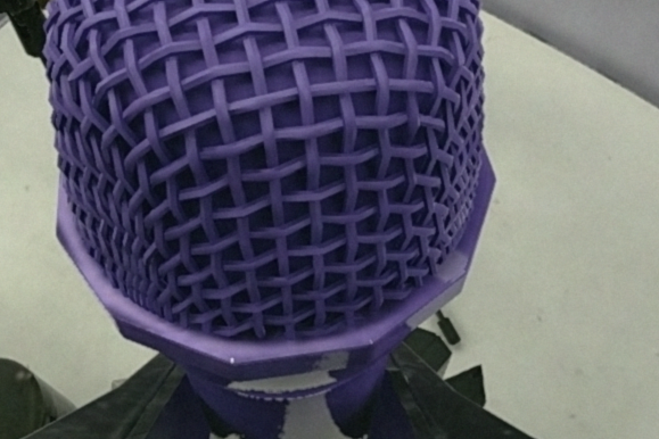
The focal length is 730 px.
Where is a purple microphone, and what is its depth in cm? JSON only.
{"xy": [293, 30], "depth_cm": 5.0}
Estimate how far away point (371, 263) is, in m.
0.07
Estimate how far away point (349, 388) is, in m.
0.10
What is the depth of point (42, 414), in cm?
30.7
